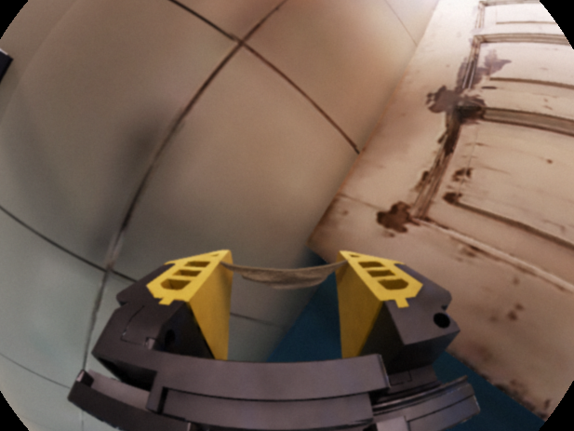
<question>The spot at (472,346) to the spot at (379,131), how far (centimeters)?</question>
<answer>roughly 31 cm</answer>
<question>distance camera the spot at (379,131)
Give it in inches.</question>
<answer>roughly 13 in</answer>
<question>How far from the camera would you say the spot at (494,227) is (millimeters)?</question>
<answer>roughly 154 mm</answer>
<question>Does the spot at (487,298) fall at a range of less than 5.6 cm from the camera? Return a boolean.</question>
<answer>false</answer>
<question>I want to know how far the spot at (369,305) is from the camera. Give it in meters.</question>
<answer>roughly 0.07 m</answer>
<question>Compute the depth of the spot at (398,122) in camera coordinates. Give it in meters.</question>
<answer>roughly 0.30 m</answer>
